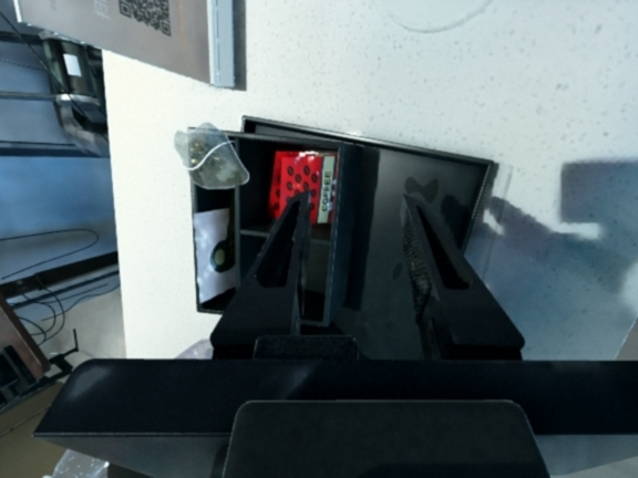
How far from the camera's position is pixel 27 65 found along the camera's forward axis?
1.221 m

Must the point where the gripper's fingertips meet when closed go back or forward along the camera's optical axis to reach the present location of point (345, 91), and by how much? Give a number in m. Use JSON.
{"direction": "forward", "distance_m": 0.150}

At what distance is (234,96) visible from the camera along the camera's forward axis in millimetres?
316

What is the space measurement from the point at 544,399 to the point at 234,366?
0.172 feet

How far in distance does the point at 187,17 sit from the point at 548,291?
406 mm

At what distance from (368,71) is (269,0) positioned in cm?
11.7

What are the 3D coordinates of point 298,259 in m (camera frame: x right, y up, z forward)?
(-0.005, -0.006, 0.085)

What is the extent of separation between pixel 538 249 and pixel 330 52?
0.255 meters

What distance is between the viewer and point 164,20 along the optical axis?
0.255 m

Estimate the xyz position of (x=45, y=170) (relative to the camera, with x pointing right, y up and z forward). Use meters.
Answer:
(-1.120, 0.282, 1.307)

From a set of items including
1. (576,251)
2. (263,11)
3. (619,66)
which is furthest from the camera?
(263,11)

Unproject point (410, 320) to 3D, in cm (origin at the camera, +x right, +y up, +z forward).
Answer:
(9.6, -8.4, 29.3)

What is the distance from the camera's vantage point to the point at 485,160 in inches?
8.69

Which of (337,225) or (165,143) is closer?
(337,225)

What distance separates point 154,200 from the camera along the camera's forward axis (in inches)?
15.62

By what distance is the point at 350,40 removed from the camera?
0.257 metres

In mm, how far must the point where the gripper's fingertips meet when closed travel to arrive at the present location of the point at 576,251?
229

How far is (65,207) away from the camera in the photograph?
55.39 inches

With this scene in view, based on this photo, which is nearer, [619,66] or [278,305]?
[278,305]

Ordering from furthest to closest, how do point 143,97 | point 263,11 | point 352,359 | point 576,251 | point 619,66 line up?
point 143,97 → point 263,11 → point 576,251 → point 619,66 → point 352,359

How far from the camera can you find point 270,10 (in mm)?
279

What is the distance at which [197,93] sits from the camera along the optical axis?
1.090 feet

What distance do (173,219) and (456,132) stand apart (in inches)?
13.62

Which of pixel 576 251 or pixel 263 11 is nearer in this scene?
pixel 576 251

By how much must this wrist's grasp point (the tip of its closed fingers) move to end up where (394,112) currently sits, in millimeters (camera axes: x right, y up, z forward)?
(55, 99, 138)

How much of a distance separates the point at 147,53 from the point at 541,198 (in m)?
0.342

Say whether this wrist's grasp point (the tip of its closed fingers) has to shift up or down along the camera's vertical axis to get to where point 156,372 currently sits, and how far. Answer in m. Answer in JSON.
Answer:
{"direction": "down", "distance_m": 0.038}
